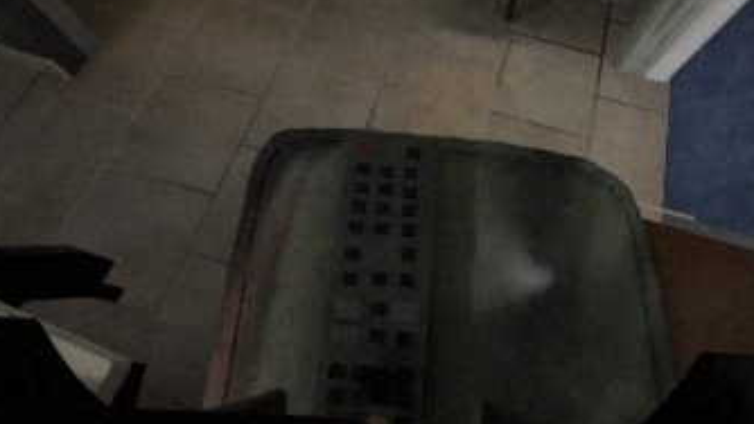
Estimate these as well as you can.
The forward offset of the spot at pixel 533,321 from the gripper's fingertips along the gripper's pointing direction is 5.7 centimeters.
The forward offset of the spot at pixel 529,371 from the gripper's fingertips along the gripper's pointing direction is 4.1 centimeters.
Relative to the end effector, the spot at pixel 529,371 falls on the right.
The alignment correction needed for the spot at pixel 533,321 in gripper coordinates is 6.6 centimeters right and 1.4 centimeters down.
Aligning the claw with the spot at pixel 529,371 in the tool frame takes 6.2 centimeters right and 2.9 centimeters down.
